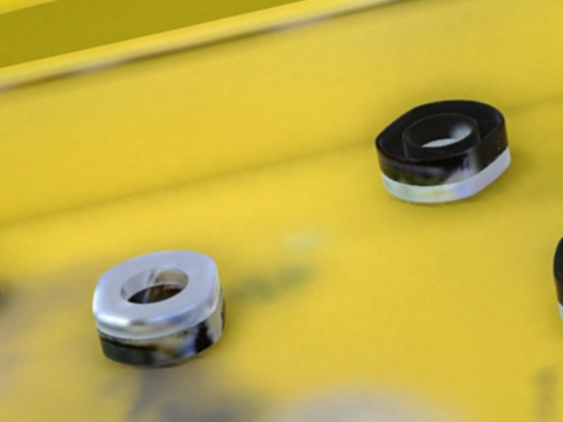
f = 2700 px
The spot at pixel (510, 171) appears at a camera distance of 56.3 centimeters.
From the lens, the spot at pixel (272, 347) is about 51.8 centimeters away.
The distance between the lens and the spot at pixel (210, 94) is 58.3 centimeters.
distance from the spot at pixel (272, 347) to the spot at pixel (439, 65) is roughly 9.5 centimeters
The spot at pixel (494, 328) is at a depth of 50.9 centimeters.
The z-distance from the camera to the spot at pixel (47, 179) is 58.2 centimeters.
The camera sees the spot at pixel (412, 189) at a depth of 55.6 centimeters.
